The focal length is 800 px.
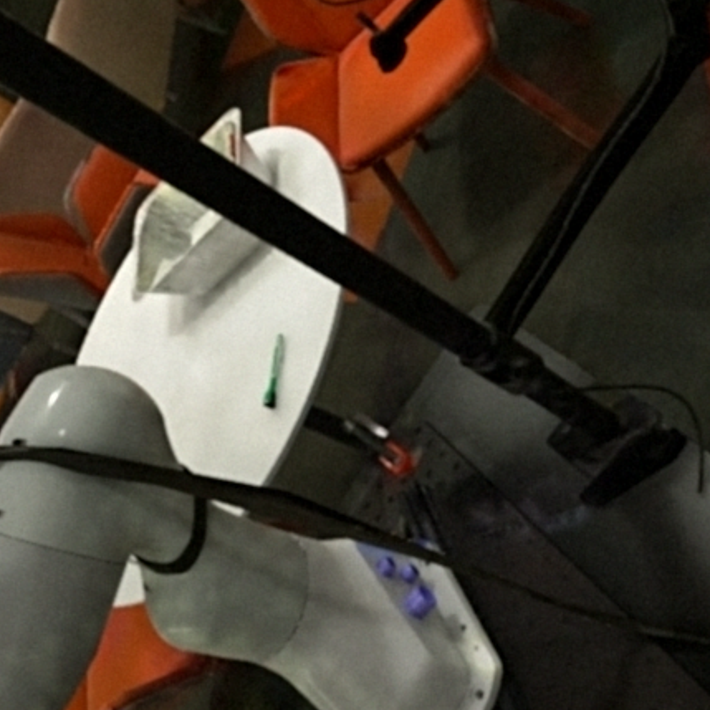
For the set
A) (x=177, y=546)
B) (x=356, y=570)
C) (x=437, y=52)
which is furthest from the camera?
(x=437, y=52)

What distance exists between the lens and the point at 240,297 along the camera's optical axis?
1358mm

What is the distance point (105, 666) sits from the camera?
178.8 centimetres

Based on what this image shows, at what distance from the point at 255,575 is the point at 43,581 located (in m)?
0.159

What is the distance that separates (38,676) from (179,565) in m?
0.114

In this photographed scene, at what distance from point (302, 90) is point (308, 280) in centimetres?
92.8

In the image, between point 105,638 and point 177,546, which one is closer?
point 177,546

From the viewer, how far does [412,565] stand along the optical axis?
27.93 inches

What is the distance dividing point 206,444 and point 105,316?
660 millimetres

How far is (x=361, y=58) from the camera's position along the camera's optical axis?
1.984 meters

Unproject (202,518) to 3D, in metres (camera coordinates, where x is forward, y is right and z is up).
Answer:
(0.580, -0.110, -0.122)

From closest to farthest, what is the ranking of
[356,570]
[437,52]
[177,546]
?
[177,546], [356,570], [437,52]

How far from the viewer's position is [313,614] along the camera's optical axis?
0.634 metres

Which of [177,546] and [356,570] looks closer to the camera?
[177,546]

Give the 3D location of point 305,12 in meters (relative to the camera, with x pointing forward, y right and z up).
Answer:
(2.101, -0.124, 0.865)

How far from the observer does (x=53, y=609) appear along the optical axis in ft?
1.660

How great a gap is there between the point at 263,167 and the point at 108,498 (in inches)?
38.96

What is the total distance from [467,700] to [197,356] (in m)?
0.882

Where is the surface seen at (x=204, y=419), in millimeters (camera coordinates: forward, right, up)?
(1292, -242, -110)

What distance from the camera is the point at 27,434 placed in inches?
20.84

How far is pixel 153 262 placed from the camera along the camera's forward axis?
151.1 cm

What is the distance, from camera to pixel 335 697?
63.8 centimetres
